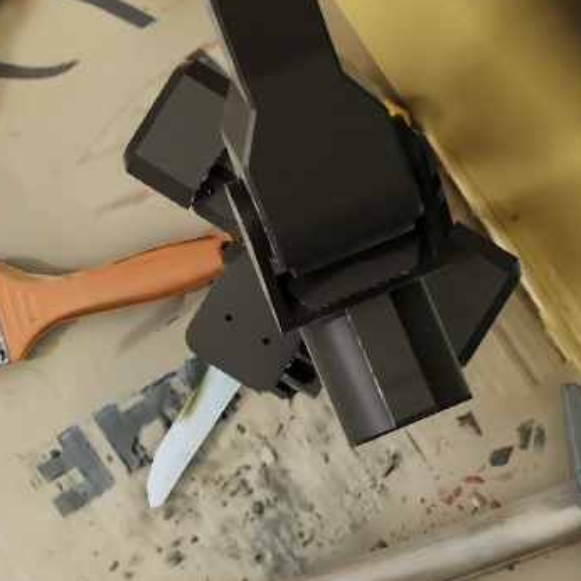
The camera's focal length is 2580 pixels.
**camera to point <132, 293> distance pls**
1.30 metres

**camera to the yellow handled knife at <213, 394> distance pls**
1.31 metres

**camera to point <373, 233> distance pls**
1.02 metres

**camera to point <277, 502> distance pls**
1.31 metres

